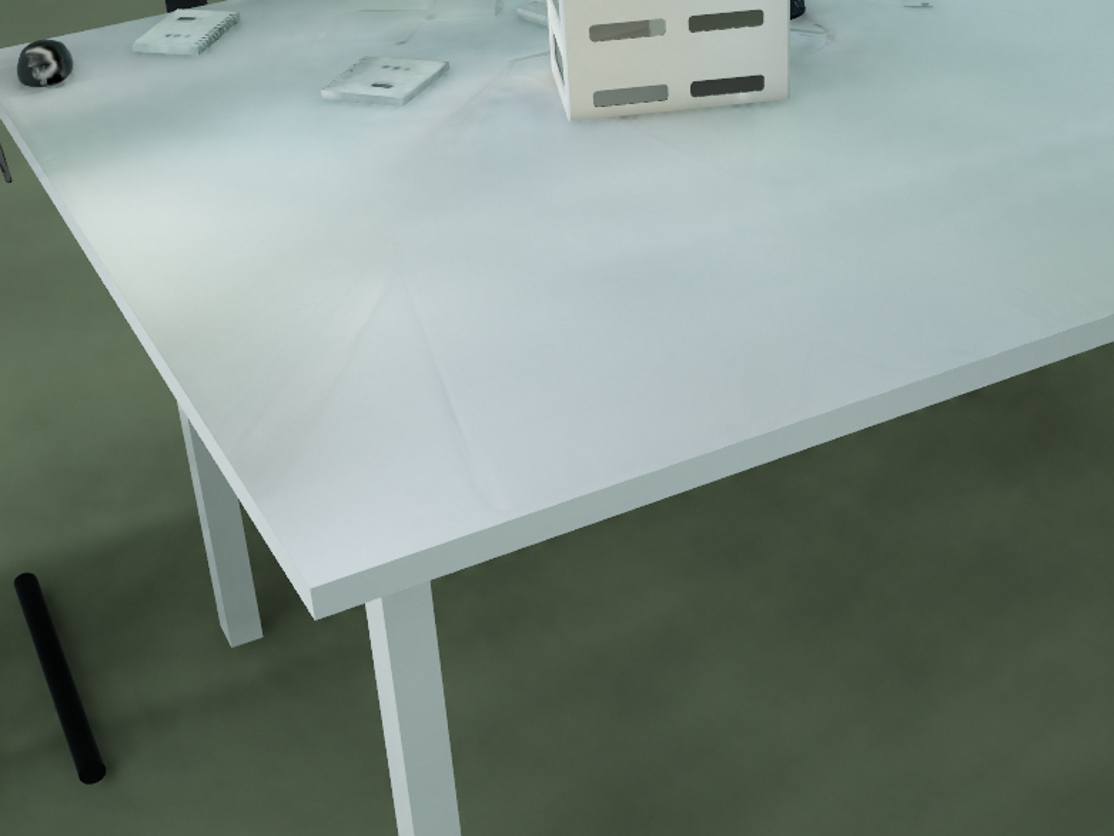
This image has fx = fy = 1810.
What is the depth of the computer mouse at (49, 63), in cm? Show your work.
Actual size ≈ 5.6 cm
Opposite edges: (17, 63), (72, 63)
Size in the image = 72 - 17 = 55 px
Depth = focal length · actual size / size in the image = 1810 · 5.6 / 55 = 184.3 cm
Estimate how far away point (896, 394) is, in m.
1.310
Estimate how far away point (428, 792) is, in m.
1.488
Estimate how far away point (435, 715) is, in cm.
145.7
